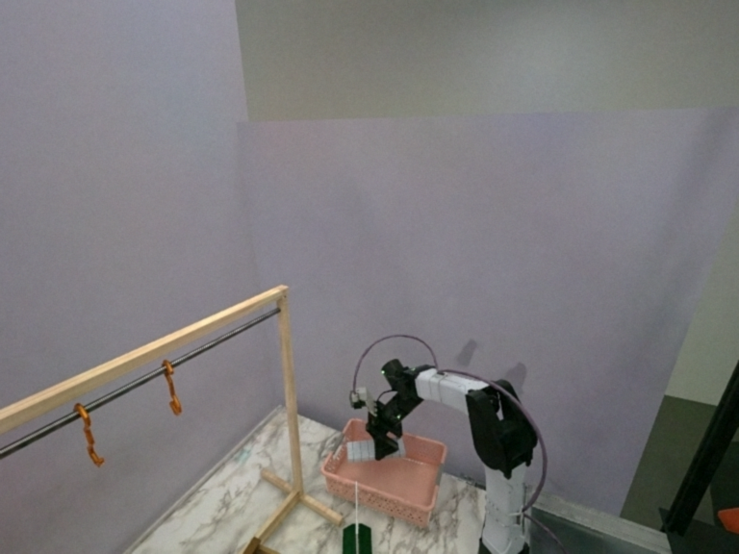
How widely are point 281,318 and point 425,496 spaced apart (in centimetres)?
62.9

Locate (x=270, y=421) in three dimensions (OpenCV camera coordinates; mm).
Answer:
(-331, 486, 1190)

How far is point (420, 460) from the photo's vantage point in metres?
1.037

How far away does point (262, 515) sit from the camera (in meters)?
0.891

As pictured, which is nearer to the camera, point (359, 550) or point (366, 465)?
point (359, 550)

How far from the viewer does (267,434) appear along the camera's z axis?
3.737ft

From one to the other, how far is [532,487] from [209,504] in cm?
86.1

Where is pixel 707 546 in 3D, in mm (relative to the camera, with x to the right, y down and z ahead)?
(780, 623, 818)

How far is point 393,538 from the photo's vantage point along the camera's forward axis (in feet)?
2.753

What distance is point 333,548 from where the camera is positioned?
0.817m

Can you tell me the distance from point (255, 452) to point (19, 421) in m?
0.779

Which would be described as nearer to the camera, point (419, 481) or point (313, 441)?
point (419, 481)

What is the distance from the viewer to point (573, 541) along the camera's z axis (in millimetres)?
839

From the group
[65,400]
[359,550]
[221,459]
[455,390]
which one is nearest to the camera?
[65,400]

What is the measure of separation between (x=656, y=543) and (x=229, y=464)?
1.103 metres

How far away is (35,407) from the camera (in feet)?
1.305

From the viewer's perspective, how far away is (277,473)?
100.3 cm
